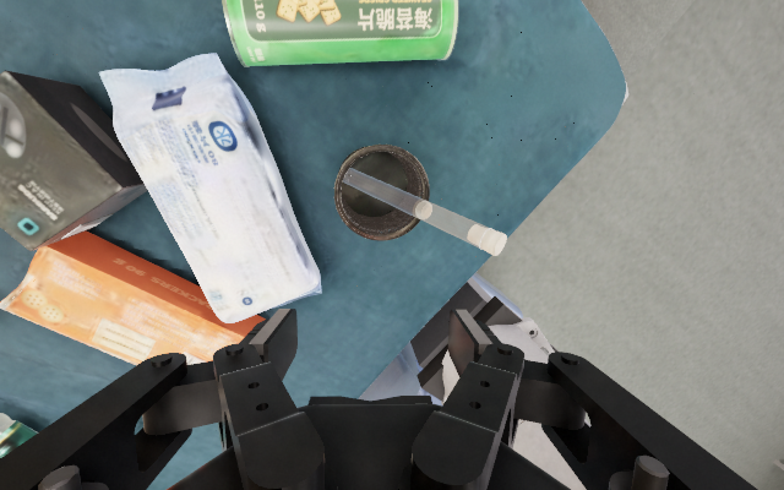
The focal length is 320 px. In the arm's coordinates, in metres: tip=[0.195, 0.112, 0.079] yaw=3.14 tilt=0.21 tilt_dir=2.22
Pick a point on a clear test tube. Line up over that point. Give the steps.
Clear test tube: pixel (371, 188)
Going straight down, the gripper lands at: (353, 229)
Gap right in the image: about 0.020 m
Gap up in the image: about 0.035 m
Image right, in the arm's axes = (cos(yaw), sin(yaw)) = (cos(3.14), sin(3.14)) = (-1.000, 0.002)
Image up, in the arm's axes = (-sin(yaw), cos(yaw)) = (-0.002, -1.000)
Move = gap right * image right + gap up * image up = 0.020 * (-1.000, 0.002) + 0.035 * (-0.002, -1.000) = (-0.020, -0.035) m
New position = tip + move = (0.195, 0.112) + (-0.020, -0.035) = (0.175, 0.077) m
Length of the move = sqrt((-0.020)^2 + (-0.035)^2) = 0.040 m
Lined up before moving (within 0.02 m)? 0.040 >= 0.02, so no
